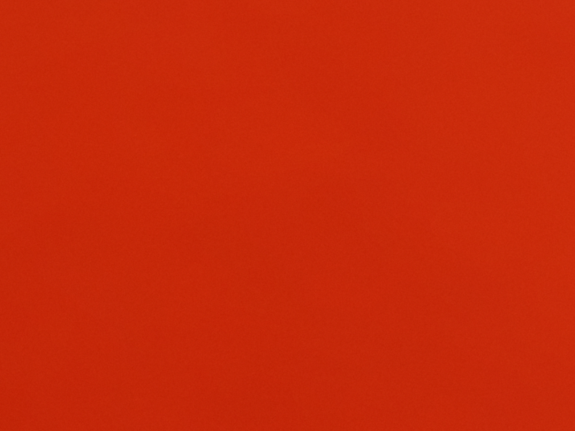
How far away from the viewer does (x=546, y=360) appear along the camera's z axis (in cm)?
6.4

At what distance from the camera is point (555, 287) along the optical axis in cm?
6.7

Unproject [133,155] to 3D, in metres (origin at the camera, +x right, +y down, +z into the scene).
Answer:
(-0.011, -0.004, 0.074)

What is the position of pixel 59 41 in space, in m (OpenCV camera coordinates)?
(-0.018, -0.014, 0.081)

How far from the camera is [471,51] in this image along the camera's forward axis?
80 millimetres

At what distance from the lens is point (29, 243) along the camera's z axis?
0.070 metres

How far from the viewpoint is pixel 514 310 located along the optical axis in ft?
0.217

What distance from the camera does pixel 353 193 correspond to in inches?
2.84

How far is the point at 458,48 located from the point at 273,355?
1.20 inches

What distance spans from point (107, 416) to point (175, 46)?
32 millimetres

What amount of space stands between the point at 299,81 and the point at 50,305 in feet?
0.084

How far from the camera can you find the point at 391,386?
0.063 m

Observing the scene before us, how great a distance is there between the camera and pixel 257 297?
0.067 metres

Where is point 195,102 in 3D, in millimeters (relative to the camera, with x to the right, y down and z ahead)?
(-7, -8, 77)

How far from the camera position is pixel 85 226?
0.071 meters

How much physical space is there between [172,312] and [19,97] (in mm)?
23

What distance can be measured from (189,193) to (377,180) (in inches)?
0.52
